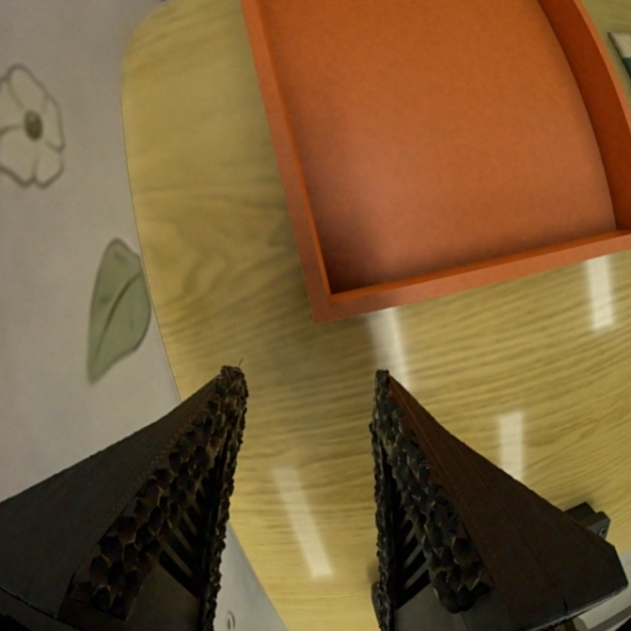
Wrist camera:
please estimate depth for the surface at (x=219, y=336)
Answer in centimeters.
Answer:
around 20.7 cm
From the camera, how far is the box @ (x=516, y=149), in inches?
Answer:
around 6.7 in
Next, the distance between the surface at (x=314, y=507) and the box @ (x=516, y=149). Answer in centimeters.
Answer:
around 26.5 cm
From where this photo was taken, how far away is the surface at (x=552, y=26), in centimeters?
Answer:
around 14.7 cm
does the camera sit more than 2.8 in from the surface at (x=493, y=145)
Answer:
yes
